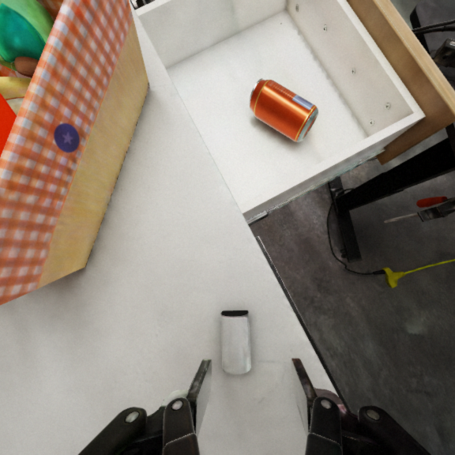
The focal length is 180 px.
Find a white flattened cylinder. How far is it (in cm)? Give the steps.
Pixel: (232, 325)
Endpoints: (222, 342), (249, 341)
Size in the image = √((249 - 222)² + (342 - 341)²) = 27 px
Physical size ≈ 2.6 cm
Depth = focal length × physical size / size in the image = 180 × 2.6 / 27 = 17.3 cm
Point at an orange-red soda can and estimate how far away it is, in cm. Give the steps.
Pixel: (265, 108)
Endpoints: (252, 91), (311, 127)
Size in the image = √((311 - 252)² + (127 - 91)²) = 69 px
Physical size ≈ 12.5 cm
Depth = focal length × physical size / size in the image = 180 × 12.5 / 69 = 32.6 cm
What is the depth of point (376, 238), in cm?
104.8
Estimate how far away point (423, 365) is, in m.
0.975
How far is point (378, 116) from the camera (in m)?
0.330
